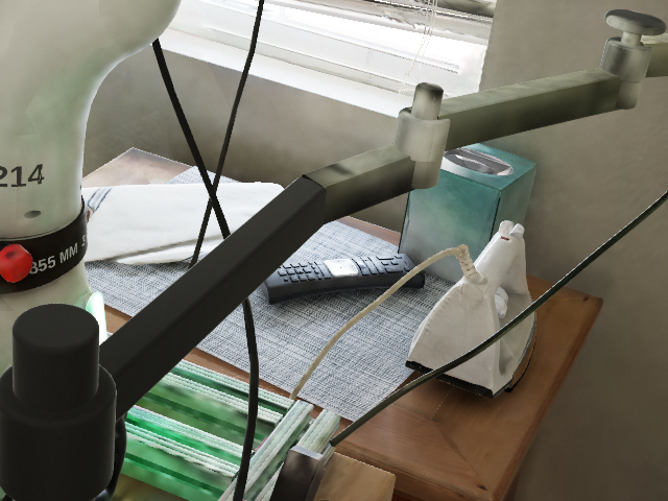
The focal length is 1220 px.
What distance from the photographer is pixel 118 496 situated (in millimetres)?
903

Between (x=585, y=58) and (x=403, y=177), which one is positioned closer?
(x=403, y=177)

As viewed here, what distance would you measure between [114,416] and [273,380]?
0.74m

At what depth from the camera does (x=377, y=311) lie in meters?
1.35

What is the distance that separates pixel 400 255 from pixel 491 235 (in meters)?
0.11

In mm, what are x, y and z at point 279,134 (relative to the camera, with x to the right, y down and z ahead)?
(-73, -155, 1627)

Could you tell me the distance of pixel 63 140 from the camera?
0.83 metres

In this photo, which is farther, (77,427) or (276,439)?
(276,439)

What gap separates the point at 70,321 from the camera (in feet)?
1.50

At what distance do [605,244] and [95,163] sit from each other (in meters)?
1.16

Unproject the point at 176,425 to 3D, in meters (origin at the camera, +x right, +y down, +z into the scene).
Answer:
(-0.119, 0.132, 0.923)

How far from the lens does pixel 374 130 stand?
1.56 metres

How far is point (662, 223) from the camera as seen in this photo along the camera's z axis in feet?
4.76

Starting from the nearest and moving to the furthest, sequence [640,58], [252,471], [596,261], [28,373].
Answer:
[28,373]
[640,58]
[252,471]
[596,261]

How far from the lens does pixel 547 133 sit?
1465 mm

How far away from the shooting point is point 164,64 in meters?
0.85

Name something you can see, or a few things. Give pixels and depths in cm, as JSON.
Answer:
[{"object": "iron power cord", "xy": [440, 256], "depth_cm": 114.8}]

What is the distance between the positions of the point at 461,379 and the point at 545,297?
0.49 m
